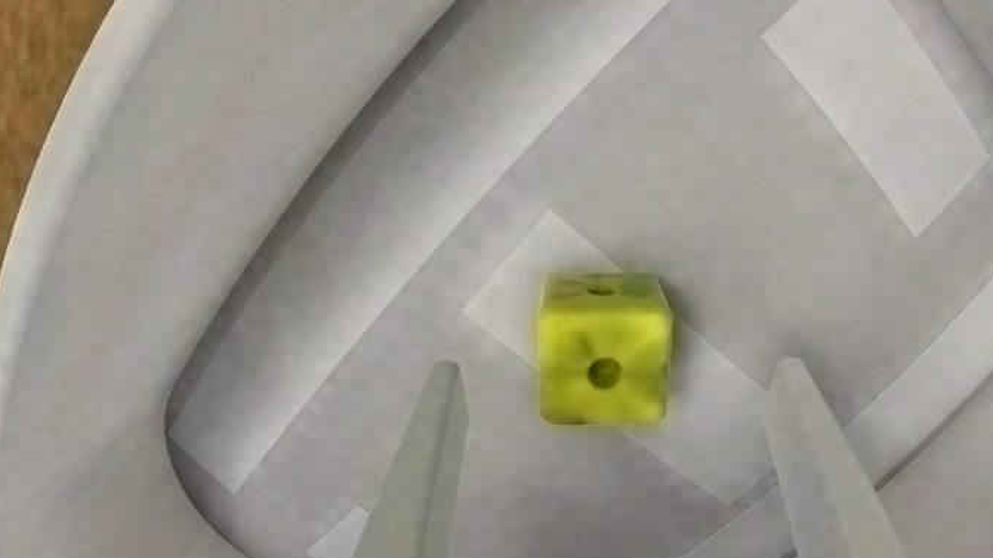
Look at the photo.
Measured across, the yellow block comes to 34 millimetres.
